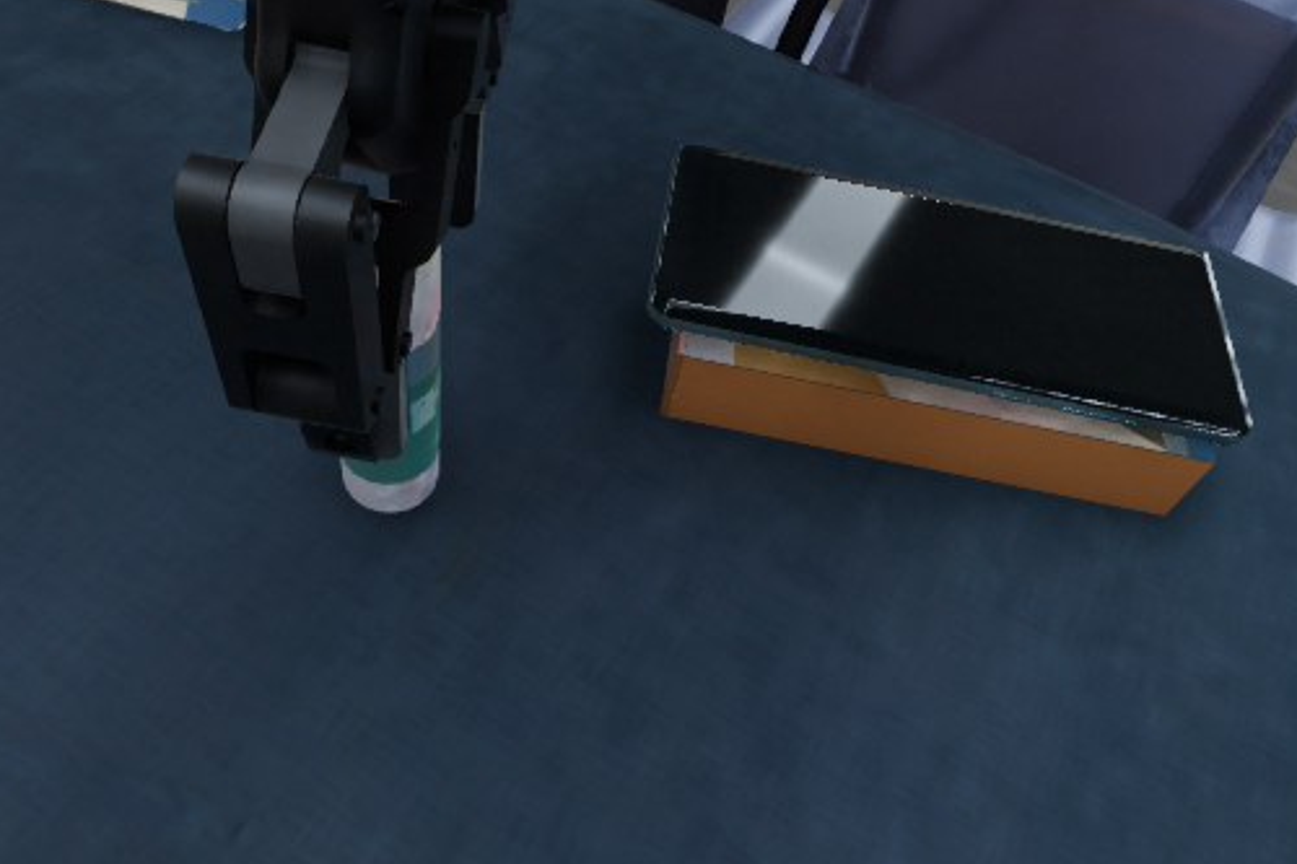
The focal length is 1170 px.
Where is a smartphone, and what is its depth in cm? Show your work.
Pixel: (893, 258)
Edge pixels: (659, 231), (1231, 351)
Size in the image = sqrt((1231 - 659)**2 + (351 - 231)**2) = 584 px
True size ~ 16.6 cm
Distance = focal length * true size / size in the image = 1170 * 16.6 / 584 = 33.3 cm
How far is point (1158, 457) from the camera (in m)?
0.32
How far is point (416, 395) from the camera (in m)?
0.27
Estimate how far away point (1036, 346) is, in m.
0.32
